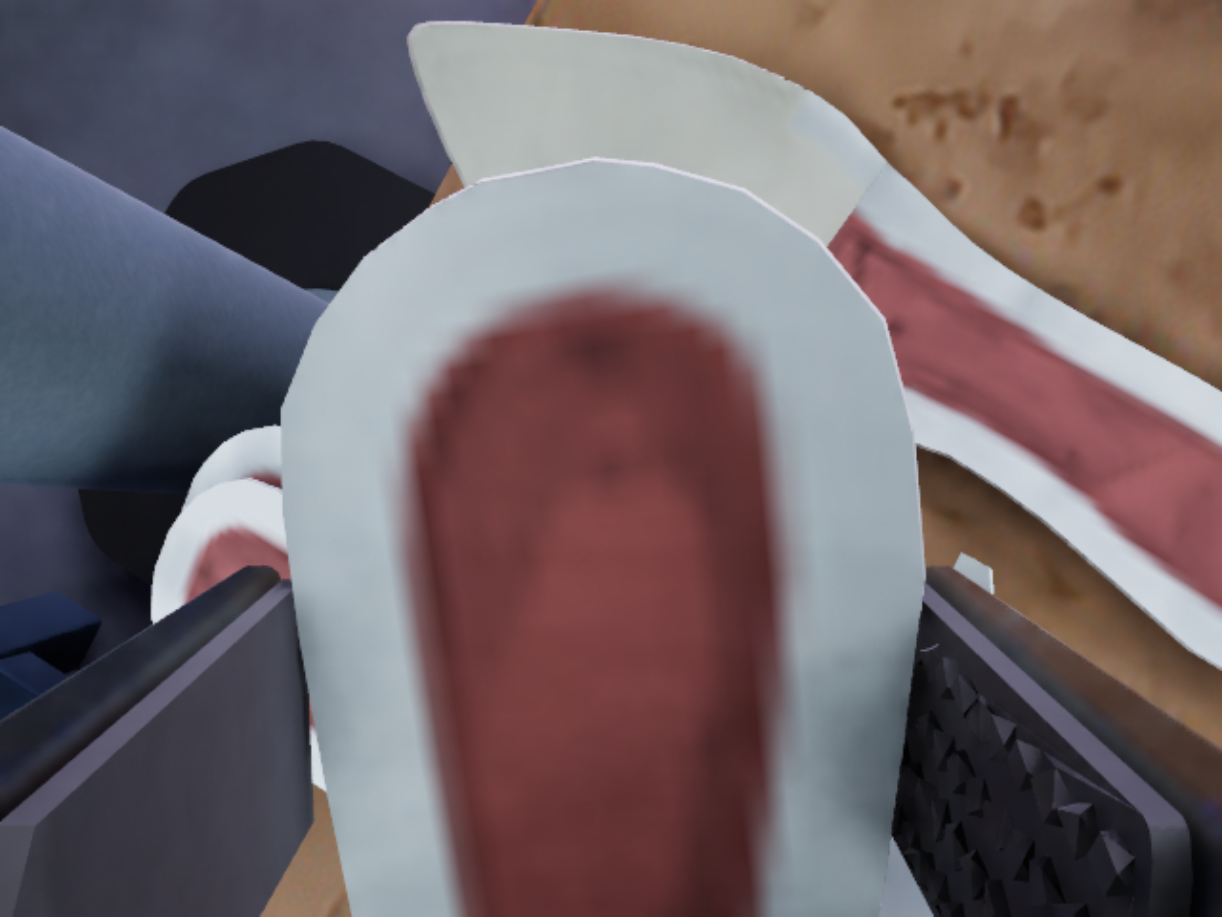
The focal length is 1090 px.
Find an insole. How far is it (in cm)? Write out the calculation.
Location: (590, 394)
Opposite edges: (286, 536), (922, 536)
Size in pixels = 922 - 286 = 636 px
Actual size ≈ 5.5 cm
Distance = focal length × actual size / size in pixels = 1090 × 5.5 / 636 = 9.4 cm
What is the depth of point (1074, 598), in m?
0.267
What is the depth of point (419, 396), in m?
0.094
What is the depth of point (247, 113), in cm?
106.1
